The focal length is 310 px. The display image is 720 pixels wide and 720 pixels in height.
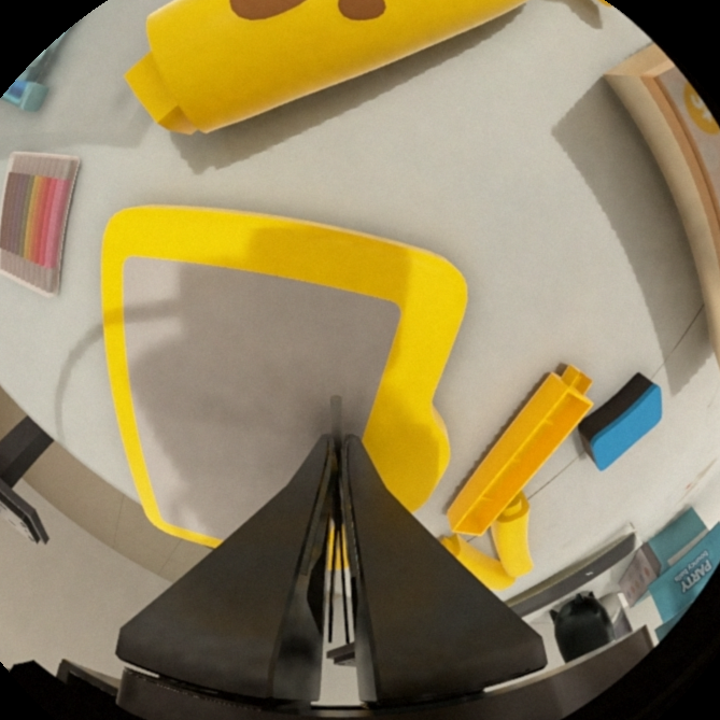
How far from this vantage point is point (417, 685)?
0.063 feet

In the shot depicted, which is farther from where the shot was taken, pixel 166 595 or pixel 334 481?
pixel 334 481

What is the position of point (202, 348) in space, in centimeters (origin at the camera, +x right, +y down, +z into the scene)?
(-5.1, -0.4, 9.3)

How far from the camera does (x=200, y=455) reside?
0.112 m

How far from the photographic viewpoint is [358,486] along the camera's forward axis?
63 mm

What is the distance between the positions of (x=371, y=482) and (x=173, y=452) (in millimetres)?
95

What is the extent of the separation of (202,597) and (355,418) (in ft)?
0.263

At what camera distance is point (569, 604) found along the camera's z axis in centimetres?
24.5

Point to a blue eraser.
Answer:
(640, 401)

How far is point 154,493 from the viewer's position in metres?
0.124

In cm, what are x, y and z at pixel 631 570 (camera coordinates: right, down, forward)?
(36.1, 26.8, 23.0)

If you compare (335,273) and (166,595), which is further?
(335,273)

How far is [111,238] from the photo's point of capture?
7.6 cm

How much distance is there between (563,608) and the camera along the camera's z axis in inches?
9.76

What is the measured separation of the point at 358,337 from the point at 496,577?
19.6 centimetres

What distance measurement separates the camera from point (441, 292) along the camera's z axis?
0.088m

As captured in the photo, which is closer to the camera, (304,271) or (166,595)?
(166,595)

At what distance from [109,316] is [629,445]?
0.791ft
